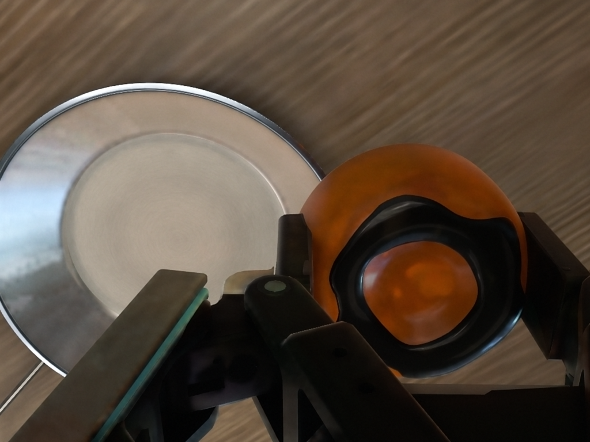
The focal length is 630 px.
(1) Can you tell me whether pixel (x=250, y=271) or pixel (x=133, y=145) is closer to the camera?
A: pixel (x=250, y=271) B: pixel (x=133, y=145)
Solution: A
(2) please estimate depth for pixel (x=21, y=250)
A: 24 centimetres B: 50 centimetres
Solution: A
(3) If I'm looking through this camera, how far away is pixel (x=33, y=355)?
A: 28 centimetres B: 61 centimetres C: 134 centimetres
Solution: A
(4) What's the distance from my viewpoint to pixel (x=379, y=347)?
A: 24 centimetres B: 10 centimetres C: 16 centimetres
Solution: C
